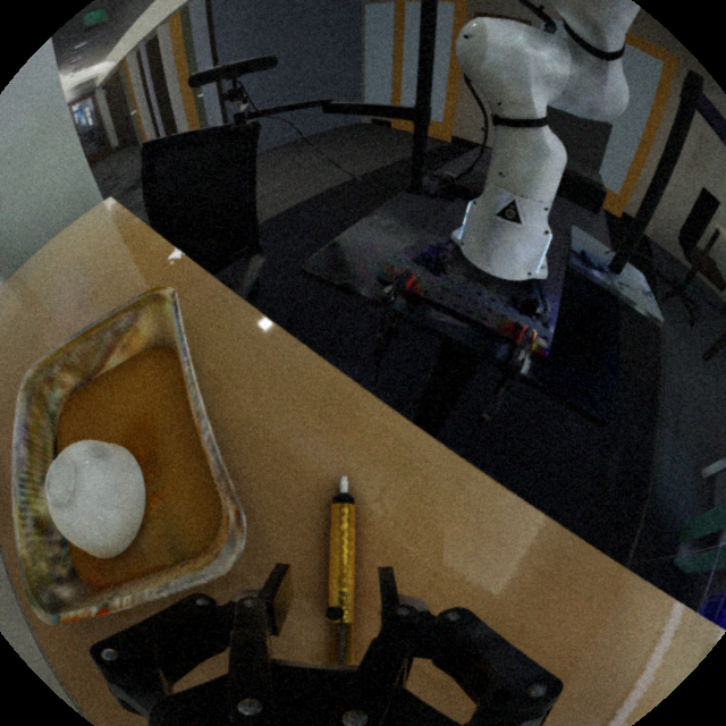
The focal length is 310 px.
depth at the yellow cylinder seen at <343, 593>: 18.7 cm
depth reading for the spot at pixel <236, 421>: 28.6 cm
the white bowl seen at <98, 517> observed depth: 17.3 cm
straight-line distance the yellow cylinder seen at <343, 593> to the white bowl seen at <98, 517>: 21.5 cm
